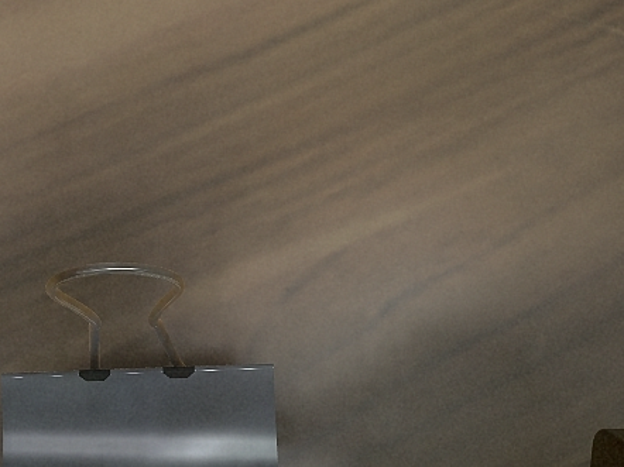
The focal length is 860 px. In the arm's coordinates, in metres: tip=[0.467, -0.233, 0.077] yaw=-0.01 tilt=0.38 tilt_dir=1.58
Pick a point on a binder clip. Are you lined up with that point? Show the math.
Binder clip: at (144, 419)
Going straight down, the gripper lands at: (262, 424)
Error right in the image ~ -0.022 m
Error up in the image ~ 0.001 m
Image right, in the arm's axes = (cos(yaw), sin(yaw)) = (cos(-0.01), sin(-0.01)) = (1.000, -0.010)
Image up, in the arm's axes = (-sin(yaw), cos(yaw)) = (0.010, 1.000)
Move = error right * image right + error up * image up = -0.022 * (1.000, -0.010) + 0.001 * (0.010, 1.000) = (-0.022, 0.001) m
Goal = tip + move = (0.467, -0.233) + (-0.022, 0.001) = (0.445, -0.232) m
Length of the move = sqrt((-0.022)**2 + 0.001**2) = 0.022 m
Lined up (within 0.02 m)? 0.022 >= 0.02, so no
